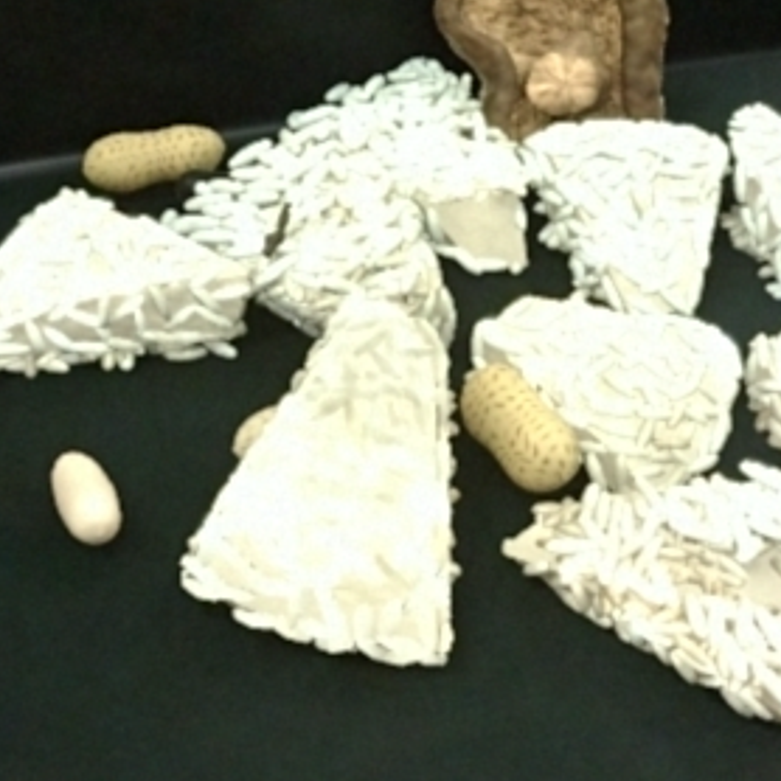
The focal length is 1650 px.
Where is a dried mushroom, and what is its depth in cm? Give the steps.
Location: (529, 4)
Endpoints: (452, 48), (665, 7)
Apparent size = sqrt((665 - 452)^2 + (48 - 7)^2) = 217 px
Actual size: about 3.1 cm
Distance from the camera = focal length * actual size / apparent size = 1650 * 3.1 / 217 = 23.6 cm
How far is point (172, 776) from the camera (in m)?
0.176
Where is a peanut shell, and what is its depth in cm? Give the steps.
Location: (192, 147)
Endpoints: (84, 168), (224, 149)
Apparent size = sqrt((224 - 84)^2 + (168 - 149)^2) = 141 px
Actual size: about 2.0 cm
Distance from the camera = focal length * actual size / apparent size = 1650 * 2.0 / 141 = 23.4 cm
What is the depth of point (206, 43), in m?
0.239
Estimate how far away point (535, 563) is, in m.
0.192
